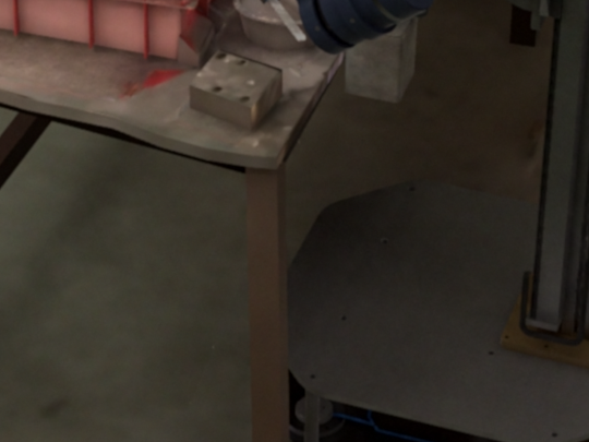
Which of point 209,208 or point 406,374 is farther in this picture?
point 209,208

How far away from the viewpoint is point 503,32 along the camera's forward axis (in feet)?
18.843

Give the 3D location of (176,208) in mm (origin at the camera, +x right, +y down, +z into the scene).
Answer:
(-209, -21, 5302)

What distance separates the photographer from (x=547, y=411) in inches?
169.31

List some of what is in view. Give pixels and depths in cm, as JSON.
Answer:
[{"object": "grey block", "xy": [220, 93], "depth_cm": 404.8}]

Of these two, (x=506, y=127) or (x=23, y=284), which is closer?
(x=23, y=284)

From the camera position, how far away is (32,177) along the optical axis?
536.7 cm

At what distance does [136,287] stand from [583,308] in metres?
1.079

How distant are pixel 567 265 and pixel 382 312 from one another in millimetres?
306

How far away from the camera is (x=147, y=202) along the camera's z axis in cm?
531.5

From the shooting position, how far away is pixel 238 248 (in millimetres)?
5218

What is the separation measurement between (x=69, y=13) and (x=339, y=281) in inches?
25.30

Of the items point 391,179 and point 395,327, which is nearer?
point 395,327

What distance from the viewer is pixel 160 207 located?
5303 millimetres

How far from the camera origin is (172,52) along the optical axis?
4171 millimetres

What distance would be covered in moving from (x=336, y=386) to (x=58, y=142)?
1.275 metres

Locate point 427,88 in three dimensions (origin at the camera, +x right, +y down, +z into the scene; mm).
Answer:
(248, -247, 5595)

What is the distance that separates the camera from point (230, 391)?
4.926m
